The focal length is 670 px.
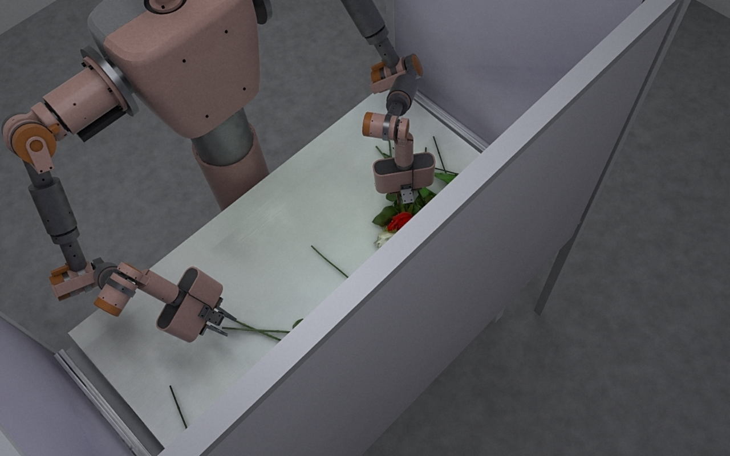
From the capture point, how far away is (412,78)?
1.609 metres

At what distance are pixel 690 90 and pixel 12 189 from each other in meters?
2.854

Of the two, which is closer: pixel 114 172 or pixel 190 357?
pixel 190 357

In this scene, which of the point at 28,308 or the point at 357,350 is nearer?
the point at 357,350

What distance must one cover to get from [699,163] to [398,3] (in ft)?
5.050

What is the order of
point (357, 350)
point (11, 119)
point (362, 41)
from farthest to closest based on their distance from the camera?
point (362, 41)
point (11, 119)
point (357, 350)

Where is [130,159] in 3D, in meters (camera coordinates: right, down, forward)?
(-0.983, -0.288, 2.822)

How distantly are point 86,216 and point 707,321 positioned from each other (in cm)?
236.2

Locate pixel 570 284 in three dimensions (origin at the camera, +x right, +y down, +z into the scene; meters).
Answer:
(0.743, 0.203, 2.437)

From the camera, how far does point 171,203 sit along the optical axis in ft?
8.869

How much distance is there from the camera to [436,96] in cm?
194.9

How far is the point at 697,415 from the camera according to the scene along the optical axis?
2190mm

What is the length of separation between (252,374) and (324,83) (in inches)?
90.34

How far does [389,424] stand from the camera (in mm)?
1599

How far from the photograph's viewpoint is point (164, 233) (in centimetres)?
263.7

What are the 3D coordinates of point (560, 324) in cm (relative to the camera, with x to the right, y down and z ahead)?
(68.6, 33.9, 236.6)

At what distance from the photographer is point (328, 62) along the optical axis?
3.017 metres

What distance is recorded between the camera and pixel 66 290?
4.997 feet

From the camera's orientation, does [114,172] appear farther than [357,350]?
Yes

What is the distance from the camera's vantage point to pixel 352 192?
71.13 inches

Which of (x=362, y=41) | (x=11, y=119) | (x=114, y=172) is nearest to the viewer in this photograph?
(x=11, y=119)

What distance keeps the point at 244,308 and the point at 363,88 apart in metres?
1.533

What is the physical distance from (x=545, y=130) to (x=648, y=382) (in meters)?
1.571
